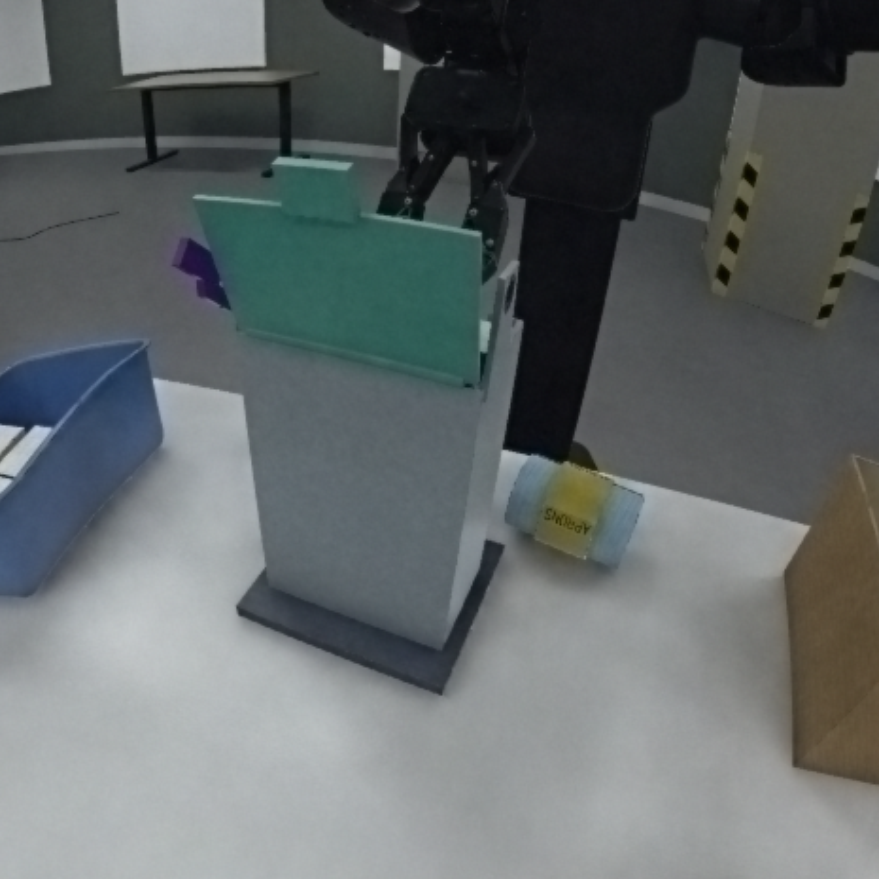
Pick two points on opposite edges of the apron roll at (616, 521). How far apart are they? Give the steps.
Real span: about 6.7 cm
Opposite edges: (601, 561), (629, 489)
Span in pixels = sqrt((629 - 601)^2 + (561 - 489)^2) = 77 px
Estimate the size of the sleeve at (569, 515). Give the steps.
Real span: about 7.3 cm
Opposite edges: (558, 547), (587, 469)
Span in pixels = sqrt((587 - 558)^2 + (547 - 469)^2) = 83 px
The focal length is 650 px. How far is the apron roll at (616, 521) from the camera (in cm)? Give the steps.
Depth = focal length * real span / span in pixels = 650 * 6.7 / 77 = 56.6 cm
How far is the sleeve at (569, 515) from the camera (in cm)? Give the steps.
Depth = focal length * real span / span in pixels = 650 * 7.3 / 83 = 57.2 cm
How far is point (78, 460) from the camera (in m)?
0.548
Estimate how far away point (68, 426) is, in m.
0.522
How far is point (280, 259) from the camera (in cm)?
30.1
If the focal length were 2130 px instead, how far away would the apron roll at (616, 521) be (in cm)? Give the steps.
Depth = focal length * real span / span in pixels = 2130 * 6.7 / 77 = 185.3 cm
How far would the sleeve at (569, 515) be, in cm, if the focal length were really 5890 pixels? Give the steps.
Depth = focal length * real span / span in pixels = 5890 * 7.3 / 83 = 518.0 cm
